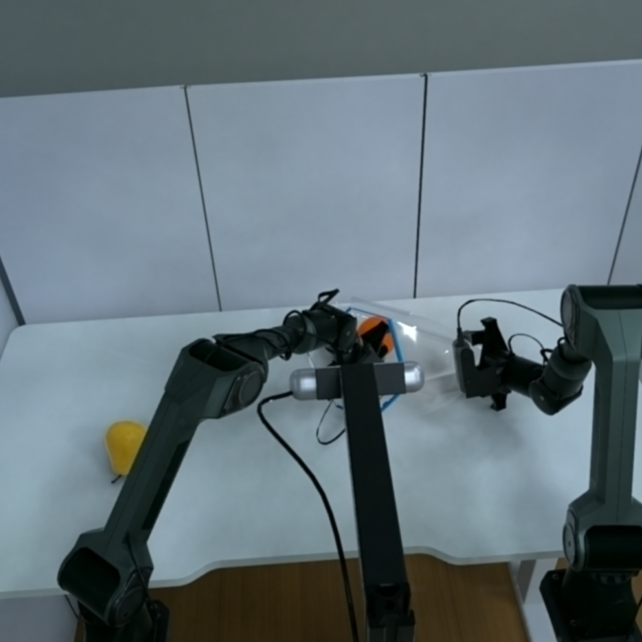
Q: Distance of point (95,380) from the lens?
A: 4.6 feet
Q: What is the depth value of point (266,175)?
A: 4.4 feet
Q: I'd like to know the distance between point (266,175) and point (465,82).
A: 1.3 feet
